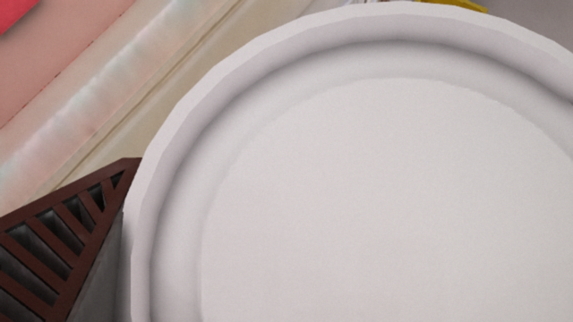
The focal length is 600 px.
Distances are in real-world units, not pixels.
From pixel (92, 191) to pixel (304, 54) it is 3.0 cm.
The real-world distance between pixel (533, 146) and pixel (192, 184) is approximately 3.9 cm.
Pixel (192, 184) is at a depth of 6.8 cm.
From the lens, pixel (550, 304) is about 6.2 cm away.
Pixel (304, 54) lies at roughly 7.3 cm from the camera.
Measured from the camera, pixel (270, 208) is 6.6 cm away.
